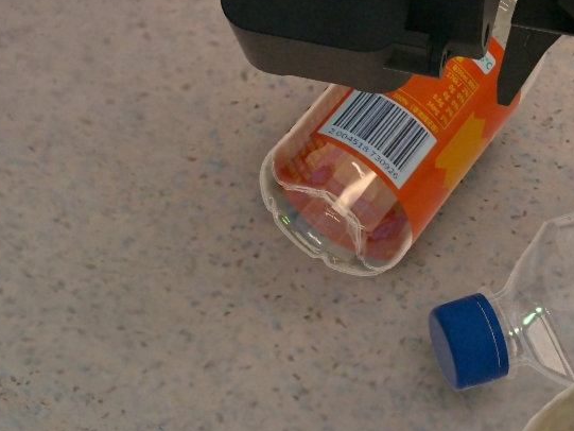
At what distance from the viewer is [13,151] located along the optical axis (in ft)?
2.288

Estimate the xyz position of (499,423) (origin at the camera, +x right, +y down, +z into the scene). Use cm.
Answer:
(7.3, 7.1, 62.6)

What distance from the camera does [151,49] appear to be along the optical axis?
0.723 metres

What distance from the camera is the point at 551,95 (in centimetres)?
70.4

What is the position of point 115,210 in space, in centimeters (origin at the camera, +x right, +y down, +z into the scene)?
(-6.4, -0.2, 68.0)

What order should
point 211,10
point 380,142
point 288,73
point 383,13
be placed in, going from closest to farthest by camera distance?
point 383,13
point 288,73
point 380,142
point 211,10

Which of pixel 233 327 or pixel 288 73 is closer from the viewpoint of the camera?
pixel 288 73

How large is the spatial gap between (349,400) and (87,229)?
0.120 metres

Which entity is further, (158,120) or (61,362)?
(158,120)

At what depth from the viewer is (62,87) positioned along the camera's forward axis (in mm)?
714

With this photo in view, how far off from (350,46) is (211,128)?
0.834ft

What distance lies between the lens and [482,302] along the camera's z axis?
606mm

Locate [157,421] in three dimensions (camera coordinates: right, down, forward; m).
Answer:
(-0.044, 0.071, 0.630)

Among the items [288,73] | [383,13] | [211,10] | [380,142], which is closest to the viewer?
[383,13]

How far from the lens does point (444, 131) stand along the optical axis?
0.635 meters

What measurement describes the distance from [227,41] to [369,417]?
0.577 ft

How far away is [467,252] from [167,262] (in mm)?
109

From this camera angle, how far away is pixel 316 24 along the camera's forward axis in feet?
1.487

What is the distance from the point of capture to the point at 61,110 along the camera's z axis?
708 millimetres

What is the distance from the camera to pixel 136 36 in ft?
2.386

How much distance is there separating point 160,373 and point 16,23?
6.80 inches

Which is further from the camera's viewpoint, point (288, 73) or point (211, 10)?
point (211, 10)
